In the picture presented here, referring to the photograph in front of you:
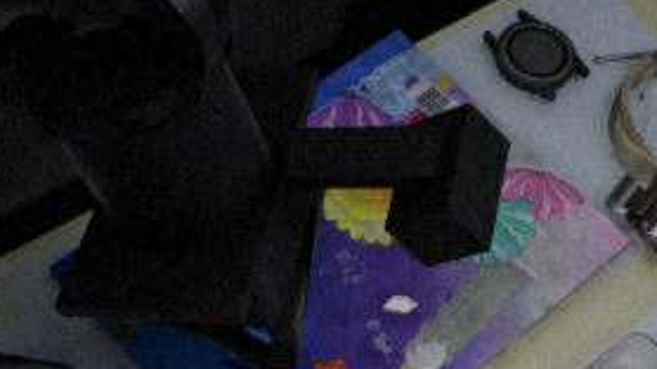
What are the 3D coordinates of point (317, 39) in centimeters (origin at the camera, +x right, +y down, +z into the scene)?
(-0.9, -12.7, 113.9)

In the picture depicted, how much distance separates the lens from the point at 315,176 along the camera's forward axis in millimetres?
399

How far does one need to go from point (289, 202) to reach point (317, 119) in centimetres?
17.6

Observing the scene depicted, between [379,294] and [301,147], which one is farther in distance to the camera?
[379,294]

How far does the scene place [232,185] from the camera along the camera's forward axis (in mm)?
406

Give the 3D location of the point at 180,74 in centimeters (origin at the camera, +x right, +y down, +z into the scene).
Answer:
(-4.2, -3.1, 36.9)

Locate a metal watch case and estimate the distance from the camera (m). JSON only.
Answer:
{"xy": [641, 211], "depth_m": 0.604}

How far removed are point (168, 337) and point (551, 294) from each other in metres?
0.169

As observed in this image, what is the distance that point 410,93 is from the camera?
0.625m

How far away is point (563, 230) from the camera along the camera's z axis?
1.950 ft

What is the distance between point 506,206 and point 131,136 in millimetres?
266

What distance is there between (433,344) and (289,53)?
0.602 metres

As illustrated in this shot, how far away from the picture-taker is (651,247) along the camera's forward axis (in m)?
0.598

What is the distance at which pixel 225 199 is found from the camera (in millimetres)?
407

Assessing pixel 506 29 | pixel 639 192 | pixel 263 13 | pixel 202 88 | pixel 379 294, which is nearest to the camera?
pixel 202 88

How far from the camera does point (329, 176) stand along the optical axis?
15.64 inches

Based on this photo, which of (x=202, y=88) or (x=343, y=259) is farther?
(x=343, y=259)

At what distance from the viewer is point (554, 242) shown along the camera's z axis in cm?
59.1
